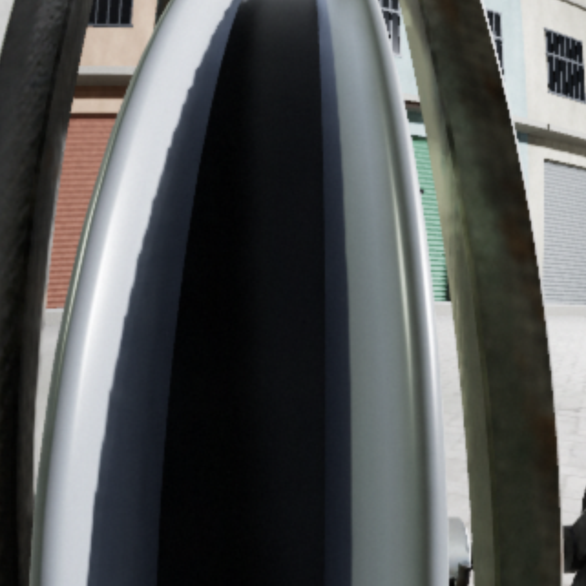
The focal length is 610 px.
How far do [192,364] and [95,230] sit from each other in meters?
0.02

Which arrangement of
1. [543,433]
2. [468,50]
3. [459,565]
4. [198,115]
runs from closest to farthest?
[198,115]
[543,433]
[468,50]
[459,565]

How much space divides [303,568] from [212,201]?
0.159ft

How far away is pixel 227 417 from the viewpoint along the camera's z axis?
65 mm

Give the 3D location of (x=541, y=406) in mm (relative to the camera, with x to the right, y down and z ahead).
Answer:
(83, 36, 187)

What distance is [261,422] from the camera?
64mm

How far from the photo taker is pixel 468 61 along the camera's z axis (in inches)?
8.14

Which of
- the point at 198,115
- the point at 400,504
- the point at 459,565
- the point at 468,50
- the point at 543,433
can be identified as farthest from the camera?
the point at 459,565

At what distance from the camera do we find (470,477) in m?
0.20

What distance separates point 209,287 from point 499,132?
0.537 ft

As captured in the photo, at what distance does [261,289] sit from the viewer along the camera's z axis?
0.07 meters

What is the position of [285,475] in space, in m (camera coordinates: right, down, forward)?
(-0.001, 0.019, 0.062)

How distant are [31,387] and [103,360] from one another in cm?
16.3

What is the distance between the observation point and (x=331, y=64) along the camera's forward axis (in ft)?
0.35

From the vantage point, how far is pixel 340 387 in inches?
2.72

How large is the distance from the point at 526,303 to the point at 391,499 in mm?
154

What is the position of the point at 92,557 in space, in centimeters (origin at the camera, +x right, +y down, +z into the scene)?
(-2.0, 2.6, 5.4)

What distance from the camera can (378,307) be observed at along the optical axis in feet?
0.22

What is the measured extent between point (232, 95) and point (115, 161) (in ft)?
0.10

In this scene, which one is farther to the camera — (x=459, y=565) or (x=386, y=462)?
(x=459, y=565)

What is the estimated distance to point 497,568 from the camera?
178 mm

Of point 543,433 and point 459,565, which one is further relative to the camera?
point 459,565

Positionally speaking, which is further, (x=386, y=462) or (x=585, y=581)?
(x=585, y=581)
